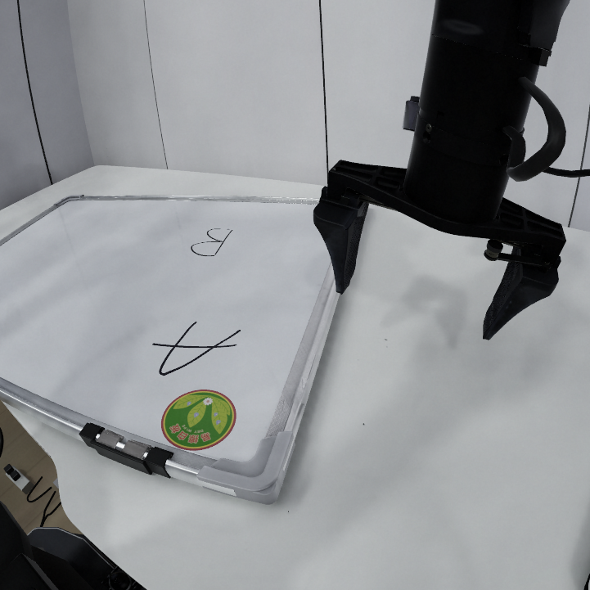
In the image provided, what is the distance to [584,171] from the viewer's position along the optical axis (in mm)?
147

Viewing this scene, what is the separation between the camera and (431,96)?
0.532 ft

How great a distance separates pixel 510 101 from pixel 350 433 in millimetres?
226

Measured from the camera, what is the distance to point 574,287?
0.37 metres

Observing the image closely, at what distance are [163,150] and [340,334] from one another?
67.4cm

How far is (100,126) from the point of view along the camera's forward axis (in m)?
0.88

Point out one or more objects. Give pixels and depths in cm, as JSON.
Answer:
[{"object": "whiteboard", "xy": [117, 296], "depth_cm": 39.8}]

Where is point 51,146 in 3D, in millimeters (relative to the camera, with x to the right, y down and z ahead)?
(-637, -368, 842)

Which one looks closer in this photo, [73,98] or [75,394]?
[75,394]

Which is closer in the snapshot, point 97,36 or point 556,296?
point 556,296

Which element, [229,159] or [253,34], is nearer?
[253,34]

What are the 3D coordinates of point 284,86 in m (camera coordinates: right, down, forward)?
(-0.020, -0.345, 0.592)

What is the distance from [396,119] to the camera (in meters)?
0.54

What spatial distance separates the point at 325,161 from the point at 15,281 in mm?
515

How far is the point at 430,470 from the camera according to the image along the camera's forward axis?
0.23m

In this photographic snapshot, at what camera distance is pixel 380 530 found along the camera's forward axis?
202 mm

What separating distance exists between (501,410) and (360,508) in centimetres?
12.9

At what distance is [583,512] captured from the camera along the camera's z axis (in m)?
0.18
